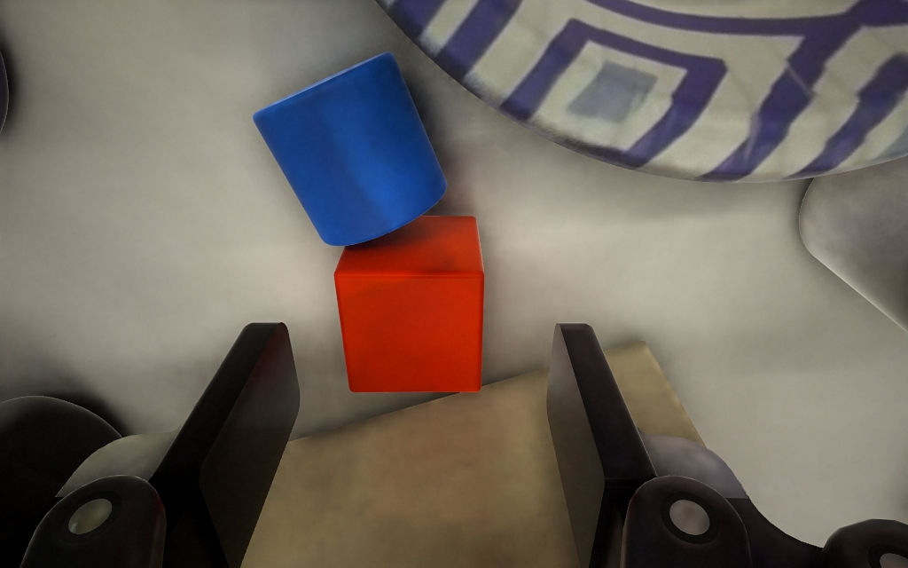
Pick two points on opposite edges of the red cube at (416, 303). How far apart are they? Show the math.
Real span ≈ 2.8 cm
Edges: (338, 303), (483, 303)
Span in the image = 483 − 338 = 145 px
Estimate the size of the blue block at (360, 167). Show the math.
Real span ≈ 2.8 cm
Edges: (320, 80), (390, 232)
Span in the image = √((390 − 320)² + (232 − 80)²) = 167 px
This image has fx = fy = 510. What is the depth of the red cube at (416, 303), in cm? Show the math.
Distance = focal length × real span ÷ span in the image = 510 × 2.8 ÷ 145 = 9.8 cm
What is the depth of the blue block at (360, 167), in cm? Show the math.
Distance = focal length × real span ÷ span in the image = 510 × 2.8 ÷ 167 = 8.6 cm
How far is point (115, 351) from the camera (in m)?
0.141
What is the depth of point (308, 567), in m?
0.116
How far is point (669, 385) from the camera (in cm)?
12.5
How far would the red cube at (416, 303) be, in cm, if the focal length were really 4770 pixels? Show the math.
Distance = focal length × real span ÷ span in the image = 4770 × 2.8 ÷ 145 = 92.1 cm
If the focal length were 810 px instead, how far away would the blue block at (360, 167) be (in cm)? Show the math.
Distance = focal length × real span ÷ span in the image = 810 × 2.8 ÷ 167 = 13.6 cm
